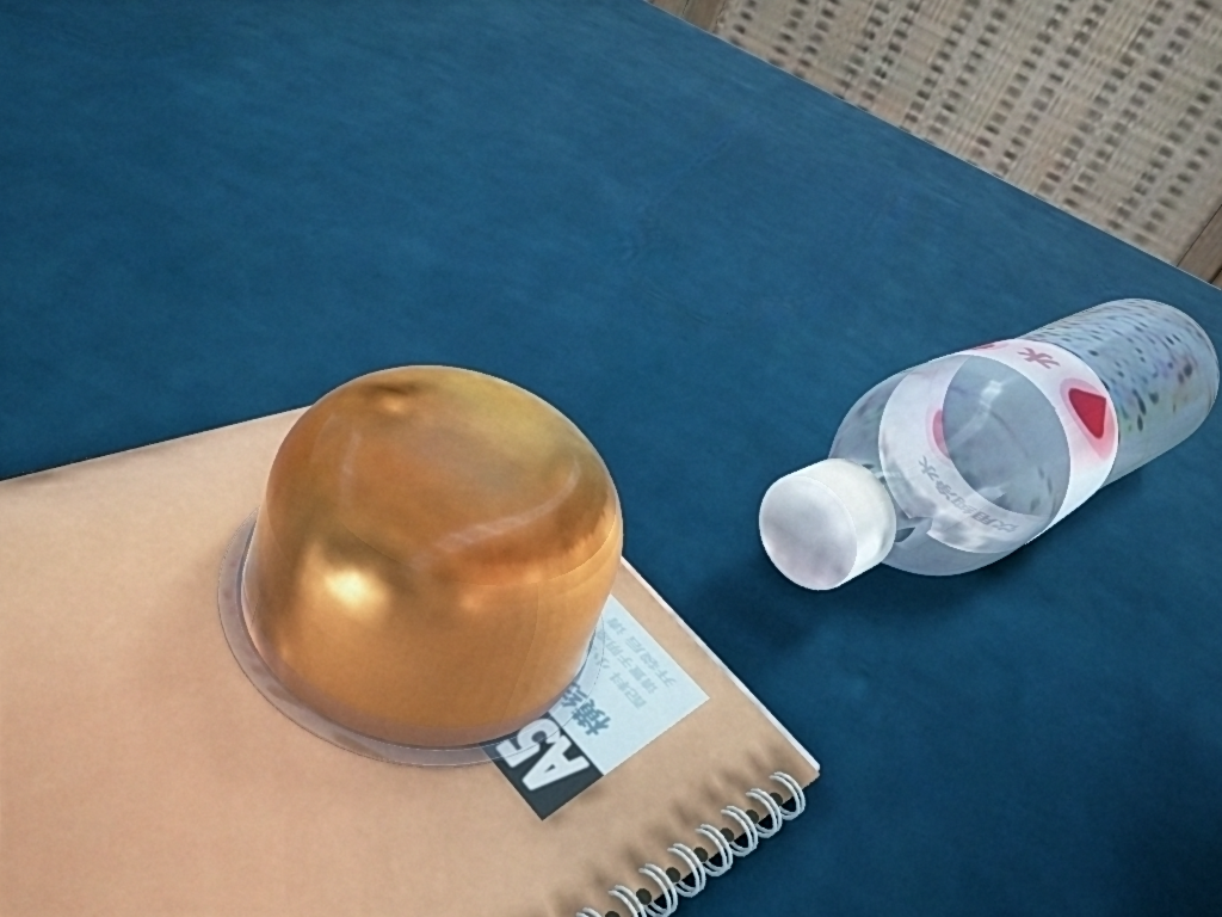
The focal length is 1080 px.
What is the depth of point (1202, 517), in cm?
41.7
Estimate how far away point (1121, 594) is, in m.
0.36
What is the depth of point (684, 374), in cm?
36.9
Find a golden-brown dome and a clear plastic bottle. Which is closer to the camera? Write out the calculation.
Golden-brown dome: pixel (434, 527), depth ~ 19.5 cm
Clear plastic bottle: pixel (1097, 397), depth ~ 32.6 cm
Compare the depths: 19.5 < 32.6
Closer to the camera: golden-brown dome
